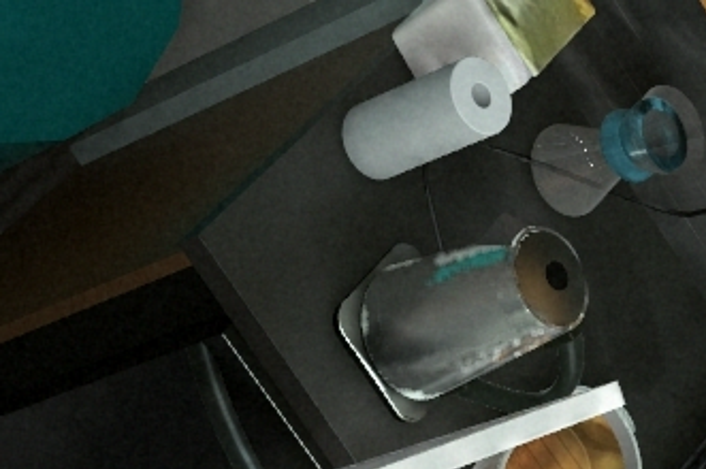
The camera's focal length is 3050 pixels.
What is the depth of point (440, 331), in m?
3.32
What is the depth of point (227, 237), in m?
3.29
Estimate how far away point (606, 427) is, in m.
3.58
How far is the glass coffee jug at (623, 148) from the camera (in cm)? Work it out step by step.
Physical size ≈ 20.9 cm
Edge pixels: (535, 182), (699, 120)
Size in pixels = √((699 - 535)² + (182 - 120)²) = 175 px
Depth = focal length × physical size / size in pixels = 3050 × 20.9 / 175 = 364.3 cm
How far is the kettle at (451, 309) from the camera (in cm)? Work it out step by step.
Physical size ≈ 25.6 cm
Edge pixels: (360, 303), (581, 318)
Size in pixels = √((581 - 360)² + (318 - 303)²) = 222 px
Depth = focal length × physical size / size in pixels = 3050 × 25.6 / 222 = 351.7 cm
